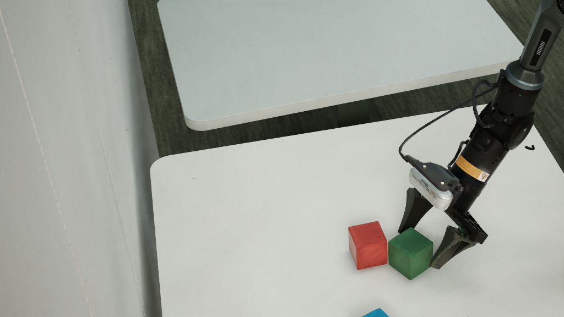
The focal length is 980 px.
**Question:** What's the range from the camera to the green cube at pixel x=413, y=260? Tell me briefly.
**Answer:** Roughly 1.48 meters.

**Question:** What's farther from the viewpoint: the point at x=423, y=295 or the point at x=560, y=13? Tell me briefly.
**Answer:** The point at x=423, y=295, it's more distant.

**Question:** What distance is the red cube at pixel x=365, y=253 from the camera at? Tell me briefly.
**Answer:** I'd estimate 1.51 meters.

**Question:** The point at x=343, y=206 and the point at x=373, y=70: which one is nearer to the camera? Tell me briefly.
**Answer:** Looks like the point at x=343, y=206.

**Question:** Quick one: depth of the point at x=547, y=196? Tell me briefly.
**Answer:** It's 1.63 meters away.

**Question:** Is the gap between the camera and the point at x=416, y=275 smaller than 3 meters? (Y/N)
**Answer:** Y

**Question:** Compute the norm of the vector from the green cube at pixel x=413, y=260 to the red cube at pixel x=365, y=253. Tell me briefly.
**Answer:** Close to 0.08 meters.

